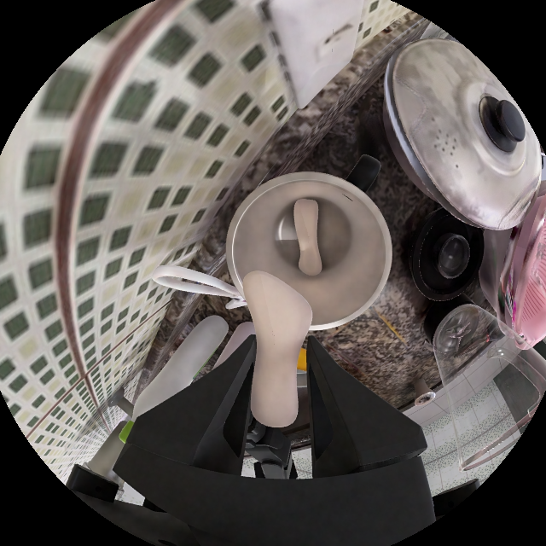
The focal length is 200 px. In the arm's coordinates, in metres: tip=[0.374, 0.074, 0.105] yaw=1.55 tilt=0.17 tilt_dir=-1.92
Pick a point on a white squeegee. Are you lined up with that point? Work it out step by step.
White squeegee: pixel (164, 270)
Where the gripper would land: (303, 260)
Error right in the image ≈ -0.090 m
Error up in the image ≈ 0.028 m (measured in the arm's xy plane; from this camera angle, the point appears below the landing spot)
Image right, in the arm's axes = (cos(yaw), sin(yaw)) = (cos(1.55), sin(1.55)) = (0.021, 1.000)
Image up, in the arm's axes = (-sin(yaw), cos(yaw)) = (-1.000, 0.021)
Move = error right × image right + error up × image up = -0.090 × (0.021, 1.000) + 0.028 × (-1.000, 0.021) = (-0.030, -0.089) m
Goal = tip + move = (0.374, 0.074) + (-0.030, -0.089) = (0.344, -0.015) m
Length of the move = √((-0.030)² + (-0.089)²) = 0.094 m
Lined up (within 0.02 m)? 0.094 ≥ 0.02, so no
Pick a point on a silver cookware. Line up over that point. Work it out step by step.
Silver cookware: pixel (450, 137)
Where the gripper would land: (303, 260)
Error right in the image ≈ 0.128 m
Error up in the image ≈ 0.141 m
Image right, in the arm's axes = (cos(yaw), sin(yaw)) = (cos(1.55), sin(1.55)) = (0.021, 1.000)
Image up, in the arm's axes = (-sin(yaw), cos(yaw)) = (-1.000, 0.021)
Move = error right × image right + error up × image up = 0.128 × (0.021, 1.000) + 0.141 × (-1.000, 0.021) = (-0.138, 0.131) m
Goal = tip + move = (0.374, 0.074) + (-0.138, 0.131) = (0.236, 0.205) m
Length of the move = √((-0.138)² + 0.131²) = 0.190 m
Lined up before moving (within 0.02 m)? 0.190 ≥ 0.02, so no
